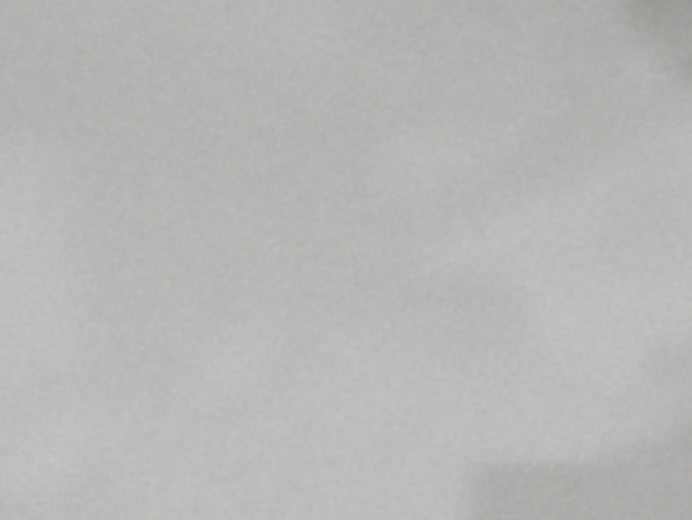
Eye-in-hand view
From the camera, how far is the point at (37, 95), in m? 0.145
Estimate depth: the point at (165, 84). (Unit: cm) 14.1
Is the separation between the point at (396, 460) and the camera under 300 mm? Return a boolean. true
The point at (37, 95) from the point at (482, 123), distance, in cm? 5.5
